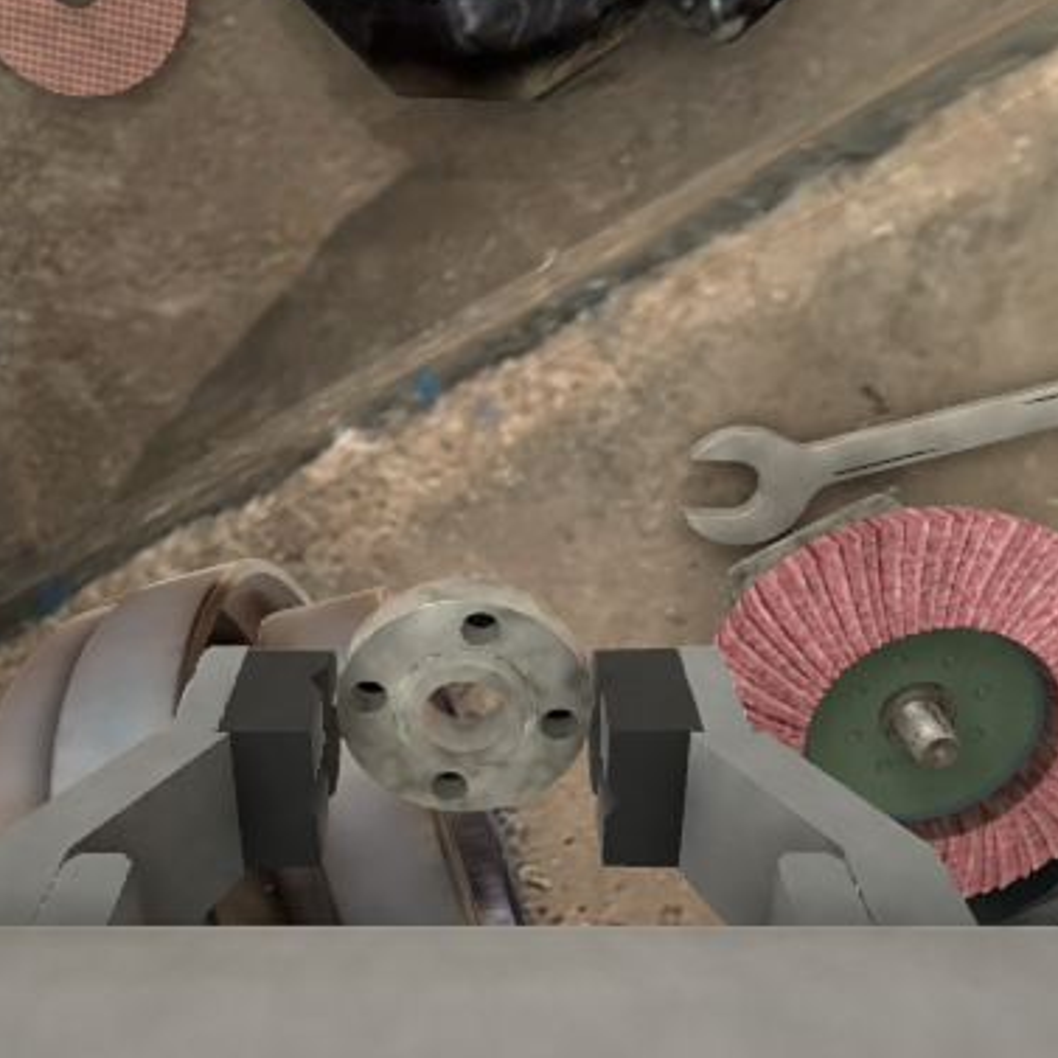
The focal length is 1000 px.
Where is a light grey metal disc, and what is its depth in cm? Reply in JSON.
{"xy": [416, 663], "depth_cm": 11.5}
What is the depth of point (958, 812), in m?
0.229
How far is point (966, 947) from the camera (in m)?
0.066
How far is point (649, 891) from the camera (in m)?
0.339
